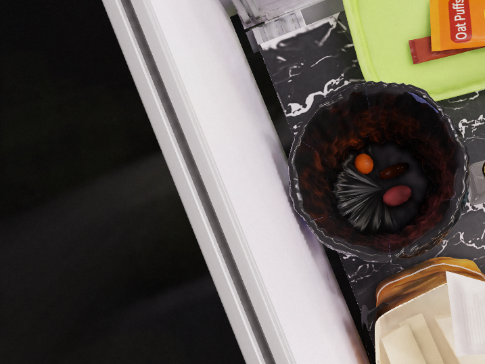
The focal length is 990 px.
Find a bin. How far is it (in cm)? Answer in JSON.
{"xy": [325, 120], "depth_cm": 142.5}
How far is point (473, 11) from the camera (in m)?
1.65
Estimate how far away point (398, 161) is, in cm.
164.2
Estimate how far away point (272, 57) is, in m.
1.69
